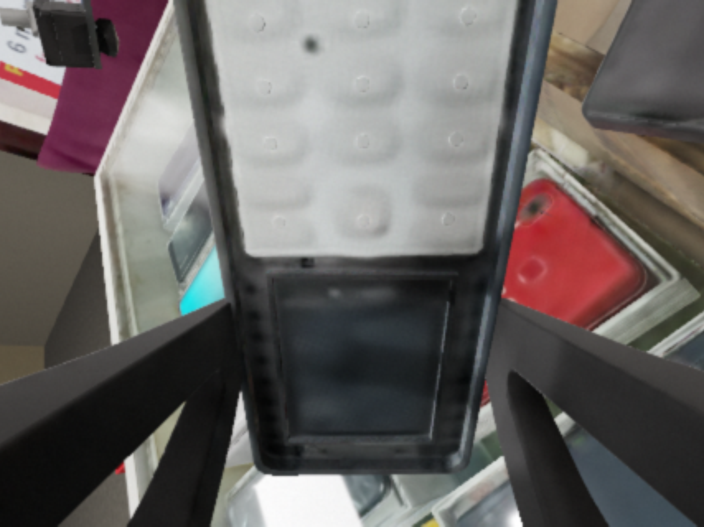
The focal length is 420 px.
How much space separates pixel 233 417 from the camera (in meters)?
0.078

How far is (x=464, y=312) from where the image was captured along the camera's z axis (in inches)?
3.18

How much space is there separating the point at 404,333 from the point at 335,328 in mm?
14

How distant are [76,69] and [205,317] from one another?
666mm

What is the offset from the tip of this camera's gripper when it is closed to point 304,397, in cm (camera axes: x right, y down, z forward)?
(-1.3, 1.7, 0.7)

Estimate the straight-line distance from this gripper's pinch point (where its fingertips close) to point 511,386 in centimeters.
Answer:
3.0

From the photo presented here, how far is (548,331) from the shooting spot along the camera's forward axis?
0.058 metres

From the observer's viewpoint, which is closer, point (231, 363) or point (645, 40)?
point (231, 363)

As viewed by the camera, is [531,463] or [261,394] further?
[261,394]

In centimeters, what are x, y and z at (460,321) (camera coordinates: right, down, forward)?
(2.1, 1.1, 8.2)

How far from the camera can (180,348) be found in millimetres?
56

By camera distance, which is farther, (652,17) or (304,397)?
(652,17)

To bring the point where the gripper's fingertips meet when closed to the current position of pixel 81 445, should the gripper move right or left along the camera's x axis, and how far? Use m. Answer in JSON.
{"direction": "left", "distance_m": 0.026}

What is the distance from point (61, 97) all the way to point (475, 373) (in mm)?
698

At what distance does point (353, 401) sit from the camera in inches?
3.63

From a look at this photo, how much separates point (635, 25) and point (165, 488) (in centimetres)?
17.3

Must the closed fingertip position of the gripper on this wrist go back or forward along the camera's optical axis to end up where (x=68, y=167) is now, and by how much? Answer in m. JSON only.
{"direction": "forward", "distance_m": 0.523}

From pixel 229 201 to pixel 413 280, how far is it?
0.115 ft

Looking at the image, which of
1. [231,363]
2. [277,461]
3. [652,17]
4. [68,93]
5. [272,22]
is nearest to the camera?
[272,22]

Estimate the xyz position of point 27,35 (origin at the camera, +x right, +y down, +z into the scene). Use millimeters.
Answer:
(-620, -436, 806)

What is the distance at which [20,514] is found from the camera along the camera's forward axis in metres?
0.031

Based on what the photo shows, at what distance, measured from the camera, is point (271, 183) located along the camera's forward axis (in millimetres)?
67

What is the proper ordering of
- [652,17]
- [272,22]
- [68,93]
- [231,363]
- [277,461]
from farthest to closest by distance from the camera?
[68,93] > [652,17] > [277,461] > [231,363] > [272,22]

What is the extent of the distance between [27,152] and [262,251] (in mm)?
1148

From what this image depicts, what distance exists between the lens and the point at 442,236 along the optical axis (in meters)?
0.072

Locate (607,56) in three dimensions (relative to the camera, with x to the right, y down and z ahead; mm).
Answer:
(83, -67, 135)

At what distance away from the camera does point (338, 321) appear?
0.269 feet
